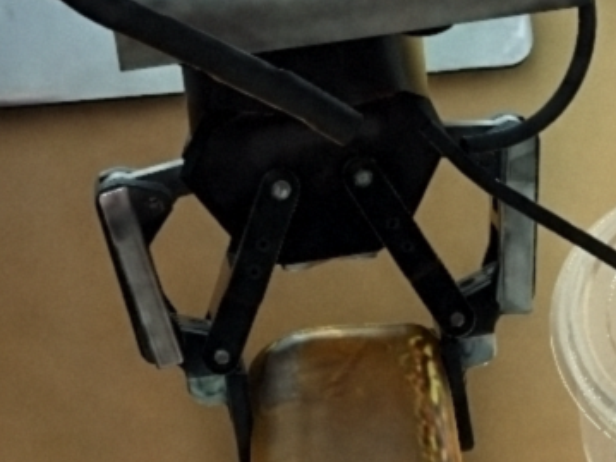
Query: Depth estimate for the spot at (259, 394), please. Tell me briefly.
Result: Its depth is about 34.4 in.
Query: Please tell me the depth of the spot at (273, 85) as seen from the camera. Tell me briefly.
Result: Estimated at 28.4 in.
Query: Is the separation between the spot at (143, 292) and the camera under 20 in?
Result: no
